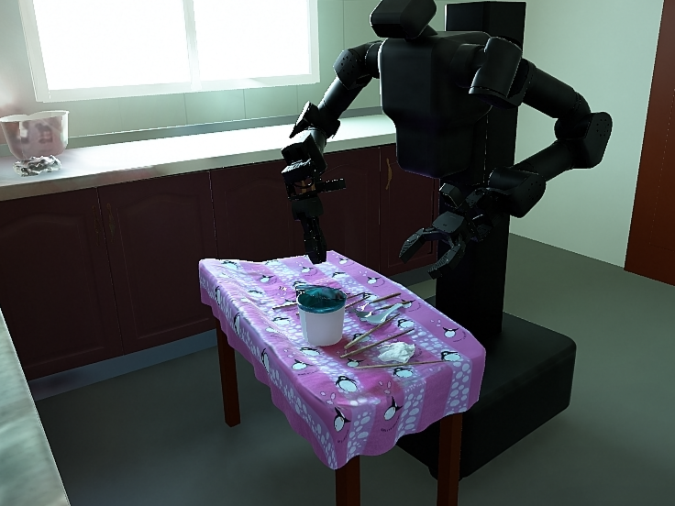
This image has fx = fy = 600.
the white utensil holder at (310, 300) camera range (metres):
1.42
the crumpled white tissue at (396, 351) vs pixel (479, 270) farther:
pixel (479, 270)
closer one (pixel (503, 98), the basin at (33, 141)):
pixel (503, 98)
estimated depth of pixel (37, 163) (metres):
2.09
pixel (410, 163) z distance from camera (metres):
1.66
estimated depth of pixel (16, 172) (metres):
2.07
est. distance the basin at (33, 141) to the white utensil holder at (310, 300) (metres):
1.47
